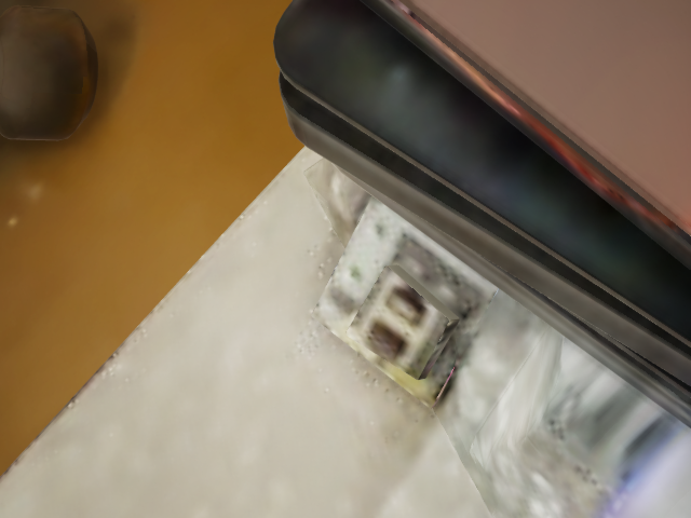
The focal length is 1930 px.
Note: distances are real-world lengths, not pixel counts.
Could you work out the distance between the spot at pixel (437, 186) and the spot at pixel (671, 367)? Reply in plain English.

Estimated: 6.5 centimeters.

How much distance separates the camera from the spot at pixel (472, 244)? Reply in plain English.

About 44.1 centimeters from the camera.

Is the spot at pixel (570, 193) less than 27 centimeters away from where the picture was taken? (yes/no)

no

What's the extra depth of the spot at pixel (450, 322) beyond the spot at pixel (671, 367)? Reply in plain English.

Approximately 6.5 centimeters.

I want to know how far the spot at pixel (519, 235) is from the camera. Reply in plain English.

Roughly 42.2 centimeters.

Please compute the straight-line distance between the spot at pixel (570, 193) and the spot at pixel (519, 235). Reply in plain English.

Looks like 1.7 centimeters.

